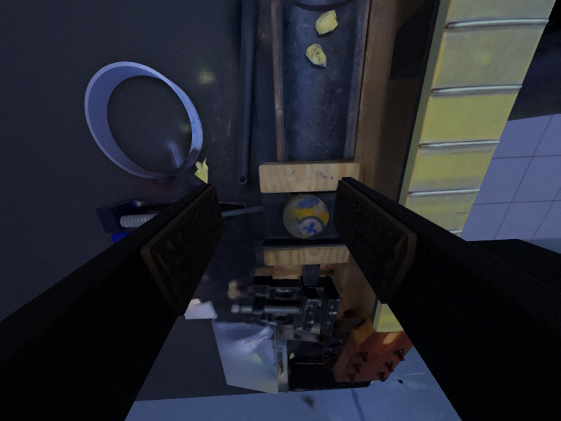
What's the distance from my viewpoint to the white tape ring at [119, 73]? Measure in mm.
Maybe 149 millimeters.
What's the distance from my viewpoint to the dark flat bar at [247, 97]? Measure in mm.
Maybe 155 millimeters.
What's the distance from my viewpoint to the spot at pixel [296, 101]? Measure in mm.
Maybe 139 millimeters.
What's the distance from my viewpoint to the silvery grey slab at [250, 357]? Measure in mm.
Maybe 260 millimeters.
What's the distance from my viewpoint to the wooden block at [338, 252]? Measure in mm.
Maybe 165 millimeters.
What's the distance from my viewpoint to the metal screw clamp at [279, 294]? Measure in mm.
Maybe 205 millimeters.
